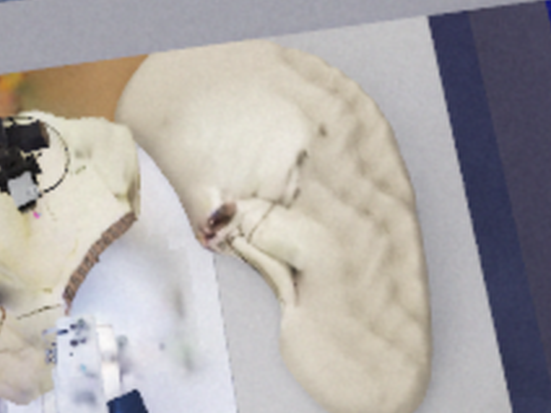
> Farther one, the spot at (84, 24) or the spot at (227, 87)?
the spot at (227, 87)
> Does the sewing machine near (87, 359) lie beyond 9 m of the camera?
no
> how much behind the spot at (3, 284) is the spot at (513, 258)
0.9 m
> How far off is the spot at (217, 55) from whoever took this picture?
4.2 m
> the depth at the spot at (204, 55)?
4.2 m
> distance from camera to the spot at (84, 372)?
3.8 m
